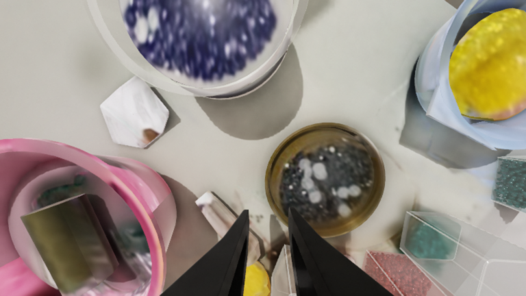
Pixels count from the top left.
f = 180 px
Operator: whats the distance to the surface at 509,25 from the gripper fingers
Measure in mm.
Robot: 221
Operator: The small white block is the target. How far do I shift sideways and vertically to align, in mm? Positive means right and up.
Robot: [-128, +43]
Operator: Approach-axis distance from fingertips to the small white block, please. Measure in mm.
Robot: 69
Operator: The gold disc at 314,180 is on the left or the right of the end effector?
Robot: right
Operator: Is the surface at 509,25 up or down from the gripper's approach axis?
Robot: up
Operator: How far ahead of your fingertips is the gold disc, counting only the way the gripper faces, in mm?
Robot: 54
